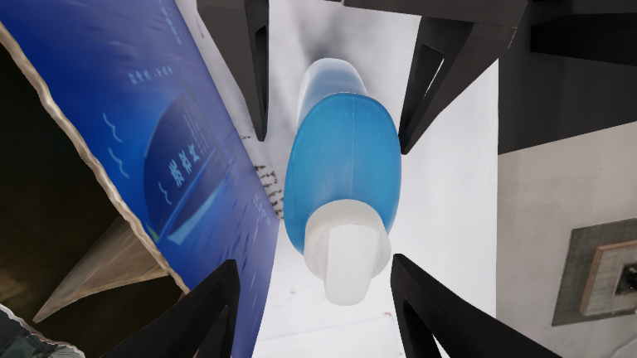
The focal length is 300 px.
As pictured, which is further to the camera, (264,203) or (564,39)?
(564,39)

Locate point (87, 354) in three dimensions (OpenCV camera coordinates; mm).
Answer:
(-145, 110, 187)

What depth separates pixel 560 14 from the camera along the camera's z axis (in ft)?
1.973

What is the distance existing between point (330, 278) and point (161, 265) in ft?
0.285

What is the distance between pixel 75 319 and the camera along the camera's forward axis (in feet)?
0.598

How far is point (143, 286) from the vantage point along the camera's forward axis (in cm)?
24.0

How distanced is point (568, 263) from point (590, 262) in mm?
95

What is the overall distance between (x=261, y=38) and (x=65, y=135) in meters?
0.165

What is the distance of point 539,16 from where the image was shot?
60.3cm

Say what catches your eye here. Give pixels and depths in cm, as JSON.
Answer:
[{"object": "blue plastic bottle", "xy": [366, 153], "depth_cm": 11.6}]

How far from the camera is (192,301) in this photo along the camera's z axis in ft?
0.242

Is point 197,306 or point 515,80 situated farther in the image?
point 515,80

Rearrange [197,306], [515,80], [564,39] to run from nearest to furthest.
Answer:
[197,306]
[564,39]
[515,80]

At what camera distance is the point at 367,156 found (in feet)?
0.381

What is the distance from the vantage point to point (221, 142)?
23.8 cm

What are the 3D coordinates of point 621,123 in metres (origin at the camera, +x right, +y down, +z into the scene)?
(0.723, -0.133, 0.711)

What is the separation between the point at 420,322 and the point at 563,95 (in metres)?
0.822

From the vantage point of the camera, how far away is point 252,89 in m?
0.144
